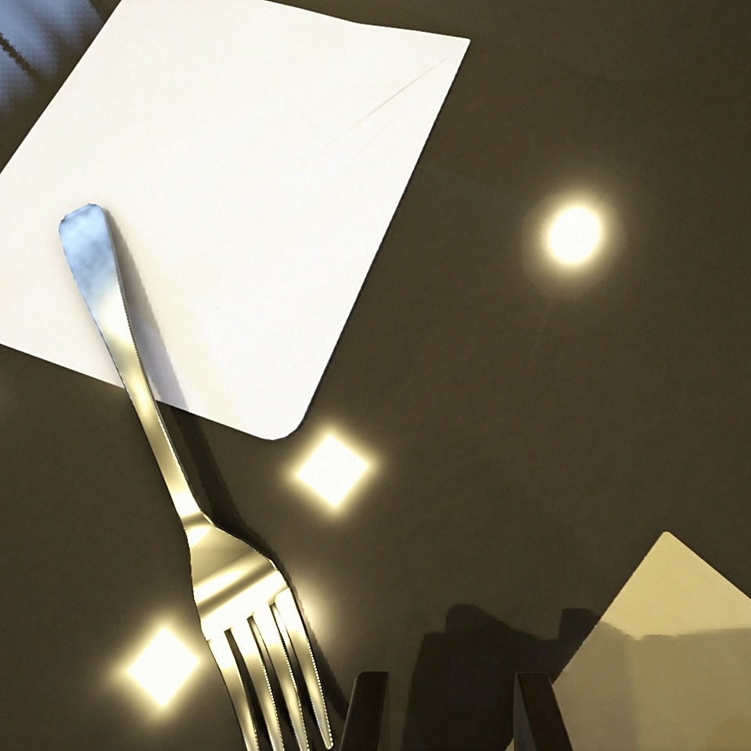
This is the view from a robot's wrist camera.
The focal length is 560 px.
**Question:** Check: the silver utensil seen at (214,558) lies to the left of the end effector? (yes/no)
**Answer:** yes

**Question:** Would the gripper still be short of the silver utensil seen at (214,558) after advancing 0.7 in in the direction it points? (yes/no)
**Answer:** yes

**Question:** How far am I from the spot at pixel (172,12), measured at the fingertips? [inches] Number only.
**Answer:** 10.8

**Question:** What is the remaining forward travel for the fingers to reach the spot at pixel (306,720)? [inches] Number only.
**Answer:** 1.2

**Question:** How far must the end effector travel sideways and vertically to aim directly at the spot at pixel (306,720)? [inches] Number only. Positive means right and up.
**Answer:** -1.5, -1.0

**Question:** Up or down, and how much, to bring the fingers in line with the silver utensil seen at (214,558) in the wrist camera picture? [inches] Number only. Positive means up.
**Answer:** 0.5

